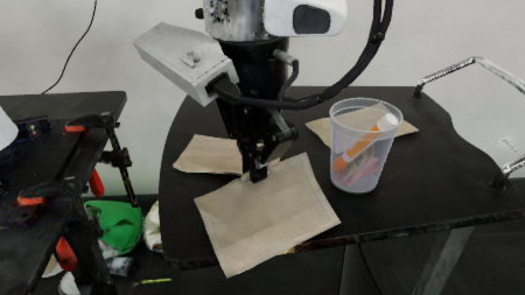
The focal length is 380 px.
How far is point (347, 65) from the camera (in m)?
1.51
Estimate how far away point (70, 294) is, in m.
1.59
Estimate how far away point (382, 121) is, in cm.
47.9
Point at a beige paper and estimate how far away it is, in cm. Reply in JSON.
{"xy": [208, 149], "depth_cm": 65.4}
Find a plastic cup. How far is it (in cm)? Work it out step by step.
Pixel: (363, 170)
Endpoints: (365, 97), (365, 193)
Span in pixels = 193 - 97 = 96 px
True span ≈ 13.5 cm
Distance from the camera = focal length · true span / span in pixels = 380 · 13.5 / 96 = 53.4 cm
